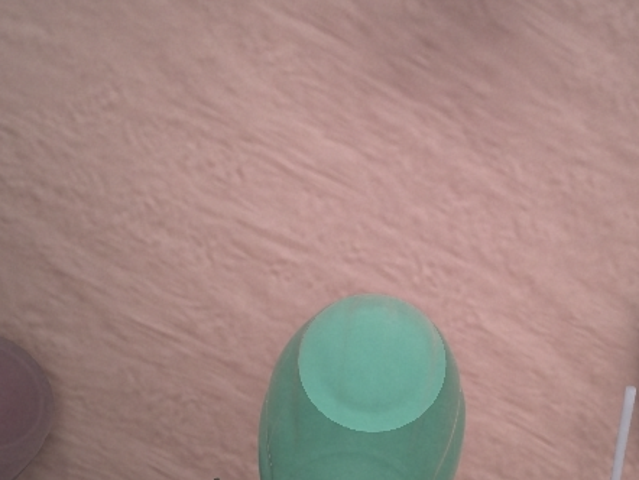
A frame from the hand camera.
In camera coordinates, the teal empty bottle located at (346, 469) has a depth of 15.8 cm.
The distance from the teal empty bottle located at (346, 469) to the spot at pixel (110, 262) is 17.6 cm.
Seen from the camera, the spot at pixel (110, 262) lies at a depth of 28.8 cm.
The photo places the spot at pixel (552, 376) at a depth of 26.4 cm.
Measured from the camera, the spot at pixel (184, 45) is 26.2 cm away.
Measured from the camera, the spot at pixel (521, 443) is 27.4 cm away.
